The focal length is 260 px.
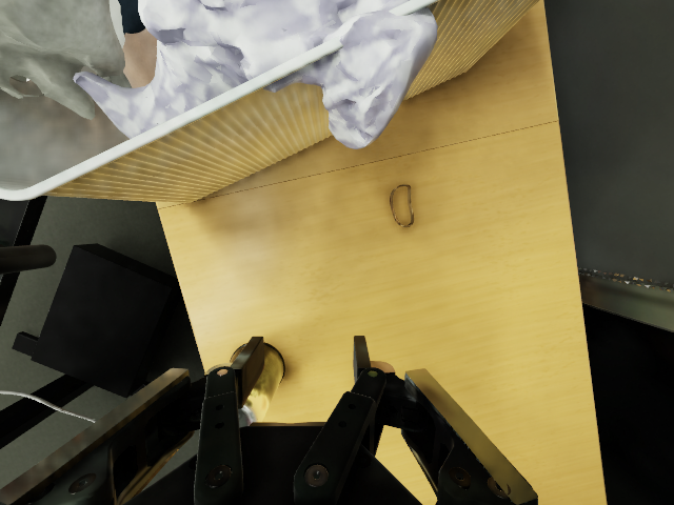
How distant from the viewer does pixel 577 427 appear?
1.097 feet

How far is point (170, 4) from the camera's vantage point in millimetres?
118

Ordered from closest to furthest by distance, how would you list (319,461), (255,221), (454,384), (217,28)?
(319,461) → (217,28) → (255,221) → (454,384)

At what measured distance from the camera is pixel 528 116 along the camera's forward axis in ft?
0.962

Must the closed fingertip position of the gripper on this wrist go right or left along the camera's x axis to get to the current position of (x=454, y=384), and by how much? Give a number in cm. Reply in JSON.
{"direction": "right", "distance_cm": 16.2}

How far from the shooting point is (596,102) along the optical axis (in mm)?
287

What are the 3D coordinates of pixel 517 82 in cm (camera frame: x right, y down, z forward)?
(19.7, -18.6, 28.9)

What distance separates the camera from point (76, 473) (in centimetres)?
7.5

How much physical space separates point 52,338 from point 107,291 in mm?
263

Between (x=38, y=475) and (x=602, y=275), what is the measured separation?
0.477 metres

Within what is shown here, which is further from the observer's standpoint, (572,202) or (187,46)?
(572,202)

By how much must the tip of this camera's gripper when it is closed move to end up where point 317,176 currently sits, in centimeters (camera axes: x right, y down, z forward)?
(-0.3, -14.7, 12.0)

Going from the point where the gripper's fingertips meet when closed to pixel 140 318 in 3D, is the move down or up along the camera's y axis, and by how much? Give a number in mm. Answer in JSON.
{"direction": "down", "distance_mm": 167}

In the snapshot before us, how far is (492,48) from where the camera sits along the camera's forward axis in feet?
0.935

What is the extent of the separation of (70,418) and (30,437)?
0.185 meters

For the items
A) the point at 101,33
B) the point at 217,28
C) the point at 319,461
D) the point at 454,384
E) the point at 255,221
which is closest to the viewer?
the point at 319,461

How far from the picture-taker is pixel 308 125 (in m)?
0.220

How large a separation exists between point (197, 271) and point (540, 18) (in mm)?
464

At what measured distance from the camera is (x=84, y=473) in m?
0.075

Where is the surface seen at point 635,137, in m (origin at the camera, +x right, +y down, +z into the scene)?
(0.293, -0.113, 0.260)

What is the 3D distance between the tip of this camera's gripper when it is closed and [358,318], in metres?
0.145

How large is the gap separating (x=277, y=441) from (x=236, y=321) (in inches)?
9.37

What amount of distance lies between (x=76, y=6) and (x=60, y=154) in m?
0.096

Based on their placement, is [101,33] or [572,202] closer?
[101,33]

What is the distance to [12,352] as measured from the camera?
3.443 feet

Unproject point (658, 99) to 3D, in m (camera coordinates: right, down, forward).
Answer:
(0.288, -0.137, 0.237)

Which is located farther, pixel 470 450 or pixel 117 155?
pixel 117 155
